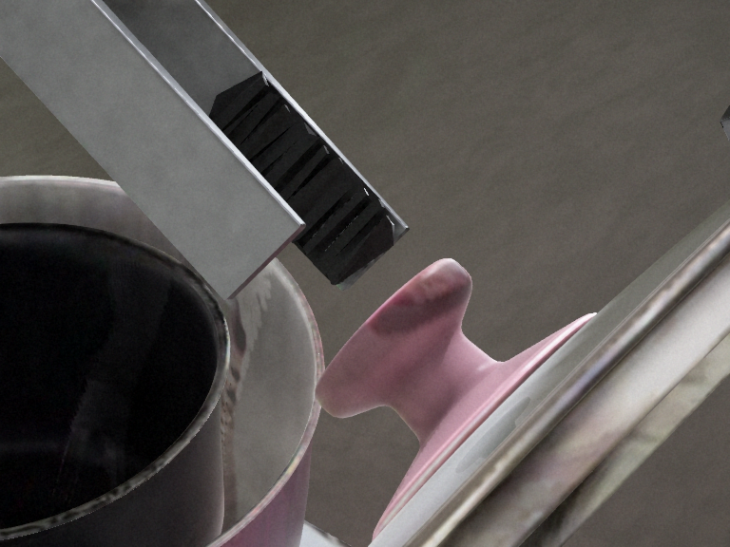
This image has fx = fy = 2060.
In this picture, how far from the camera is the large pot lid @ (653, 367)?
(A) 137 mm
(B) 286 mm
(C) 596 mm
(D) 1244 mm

B

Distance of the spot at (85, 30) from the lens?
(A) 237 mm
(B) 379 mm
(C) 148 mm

B

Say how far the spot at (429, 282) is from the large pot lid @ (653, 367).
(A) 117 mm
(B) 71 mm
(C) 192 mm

A

